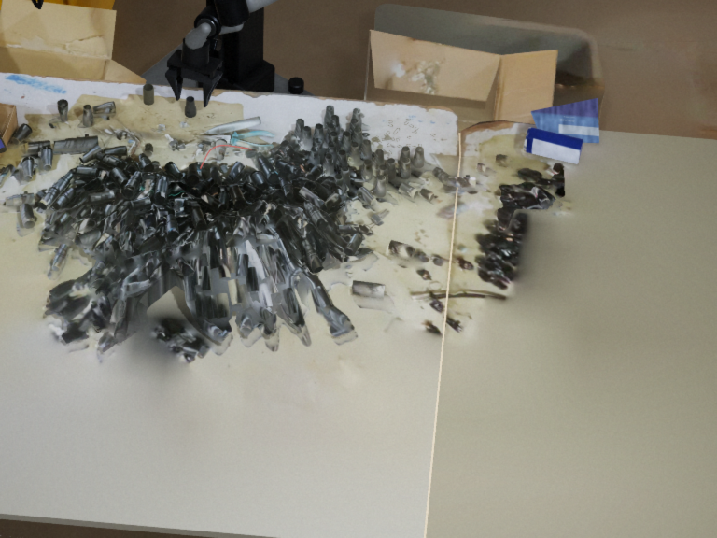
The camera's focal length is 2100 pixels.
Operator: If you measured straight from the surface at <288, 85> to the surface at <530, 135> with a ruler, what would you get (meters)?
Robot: 1.1 m
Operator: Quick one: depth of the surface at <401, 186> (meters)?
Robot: 4.3 m
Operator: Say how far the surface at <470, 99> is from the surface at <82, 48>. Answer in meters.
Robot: 0.9 m
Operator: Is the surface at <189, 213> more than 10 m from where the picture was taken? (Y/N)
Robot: N
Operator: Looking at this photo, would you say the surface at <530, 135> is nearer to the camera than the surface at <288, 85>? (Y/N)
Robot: Y
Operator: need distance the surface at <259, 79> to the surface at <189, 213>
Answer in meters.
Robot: 1.2 m
